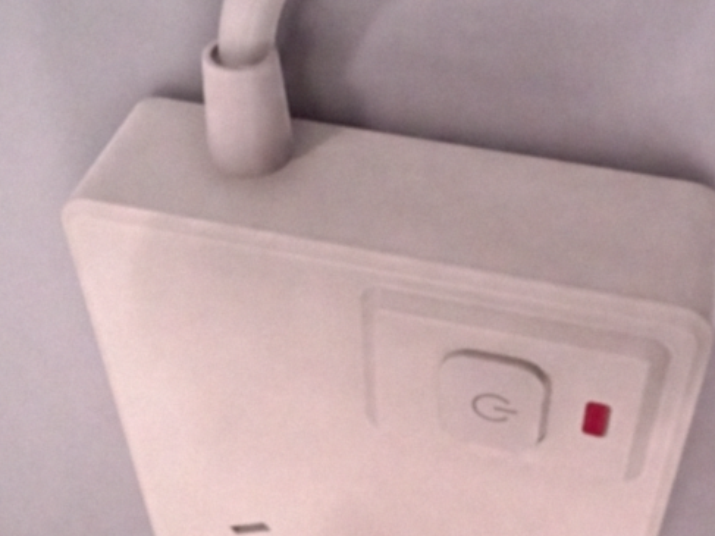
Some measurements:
[request] Has the spot at (339, 329) got more than 9.8 in of space between it and the camera? Yes or no?
[reply] No.
[request] Camera-to-white power strip seen at (463, 453) range? Answer in a sentence.
[reply] It's 6.1 in away.
[request] Guess how far the spot at (483, 401) is from the lens. Answer in a sentence.
[reply] The depth is 5.5 in.
[request] I need to know: is the spot at (176, 312) over 10 in from the camera? Yes or no?
[reply] No.
[request] How much distance lies between the white power strip seen at (463, 453) and the spot at (695, 143), point to point? Answer in a sentence.
[reply] That's roughly 2.1 in.
[request] What is the depth value of the spot at (373, 455)? Answer in a sentence.
[reply] It's roughly 6.4 in from the lens.
[request] Tell me how far into the scene the spot at (427, 44) sits, measured from the camera. Tell me briefly.
[reply] Looks like 5.6 in.
[request] Is the spot at (223, 360) more than 10 in from where the picture was taken? Yes or no?
[reply] No.
